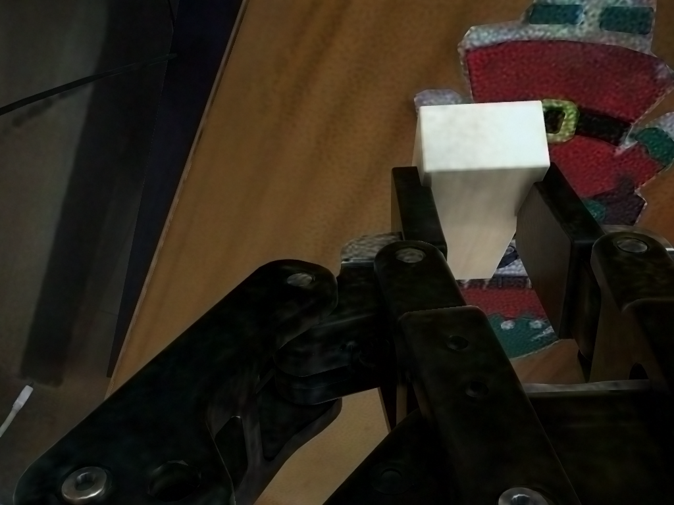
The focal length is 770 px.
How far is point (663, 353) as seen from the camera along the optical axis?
94 millimetres

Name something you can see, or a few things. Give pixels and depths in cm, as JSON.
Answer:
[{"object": "white cable", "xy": [25, 392], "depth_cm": 50.5}]

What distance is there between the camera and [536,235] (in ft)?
0.508

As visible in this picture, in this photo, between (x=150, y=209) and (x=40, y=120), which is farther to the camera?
(x=40, y=120)

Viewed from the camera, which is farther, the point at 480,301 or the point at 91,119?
the point at 91,119

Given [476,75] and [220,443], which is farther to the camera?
[476,75]

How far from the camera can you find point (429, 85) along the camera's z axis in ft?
0.722

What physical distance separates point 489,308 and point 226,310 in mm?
185

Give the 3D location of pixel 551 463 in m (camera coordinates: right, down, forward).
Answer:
(0.022, 0.022, 0.079)

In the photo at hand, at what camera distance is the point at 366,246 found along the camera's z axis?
13.8 cm

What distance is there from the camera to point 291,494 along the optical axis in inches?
14.59

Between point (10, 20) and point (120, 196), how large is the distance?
0.363 meters

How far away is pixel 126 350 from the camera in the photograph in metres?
0.298

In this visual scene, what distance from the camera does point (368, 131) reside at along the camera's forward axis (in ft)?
0.756

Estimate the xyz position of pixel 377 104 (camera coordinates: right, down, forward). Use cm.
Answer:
(1.2, -4.3, 22.4)

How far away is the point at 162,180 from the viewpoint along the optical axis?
0.911 metres

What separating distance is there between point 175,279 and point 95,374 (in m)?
1.616
